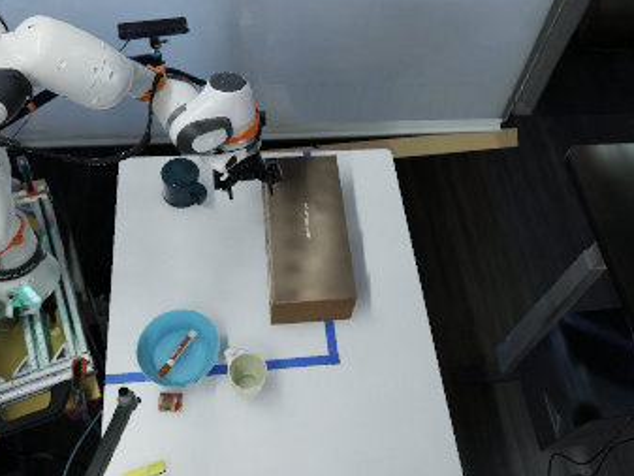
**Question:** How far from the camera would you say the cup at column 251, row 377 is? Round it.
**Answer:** The cup at column 251, row 377 sits 1.5 meters from the camera.

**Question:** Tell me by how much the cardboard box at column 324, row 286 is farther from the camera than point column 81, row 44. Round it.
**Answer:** With point column 81, row 44 set to zero depth, the cardboard box at column 324, row 286 sits at 0.5 meters.

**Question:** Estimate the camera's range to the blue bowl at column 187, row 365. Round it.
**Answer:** The camera's distance to the blue bowl at column 187, row 365 comes out to 1.5 meters.

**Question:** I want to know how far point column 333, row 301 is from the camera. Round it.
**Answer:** The camera is separated from point column 333, row 301 by 1.5 meters.

